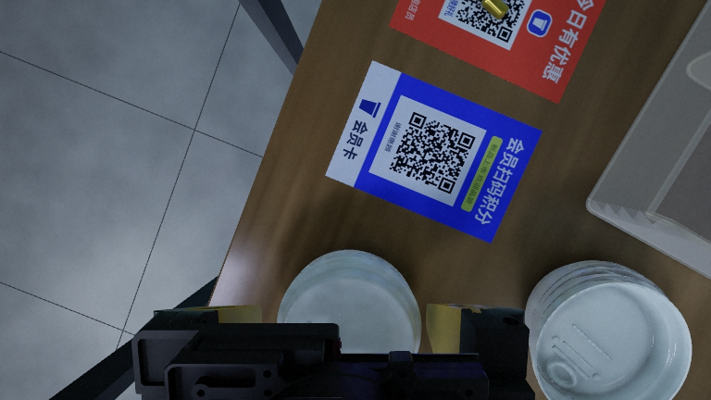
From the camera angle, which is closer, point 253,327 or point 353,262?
point 253,327

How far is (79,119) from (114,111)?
0.434 feet

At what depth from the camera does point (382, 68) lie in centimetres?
23.0

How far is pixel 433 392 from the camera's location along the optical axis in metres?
0.11

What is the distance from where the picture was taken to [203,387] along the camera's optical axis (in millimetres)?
108

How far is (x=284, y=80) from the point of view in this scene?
50.04 inches

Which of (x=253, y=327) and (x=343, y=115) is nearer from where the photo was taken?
(x=253, y=327)

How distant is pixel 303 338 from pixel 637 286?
7.03 inches

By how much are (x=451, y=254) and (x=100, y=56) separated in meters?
1.51

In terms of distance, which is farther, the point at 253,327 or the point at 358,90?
the point at 358,90

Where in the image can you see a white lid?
(597, 343)

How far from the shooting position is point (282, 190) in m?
0.24

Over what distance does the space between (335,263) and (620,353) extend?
0.574 feet

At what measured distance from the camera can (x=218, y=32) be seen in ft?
4.14

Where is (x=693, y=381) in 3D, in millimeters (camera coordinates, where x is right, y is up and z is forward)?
(228, -123, 244)

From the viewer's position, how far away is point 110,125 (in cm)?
129.5

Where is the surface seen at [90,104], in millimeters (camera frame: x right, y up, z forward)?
(-945, 341, 1290)

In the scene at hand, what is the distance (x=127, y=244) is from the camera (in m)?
1.33
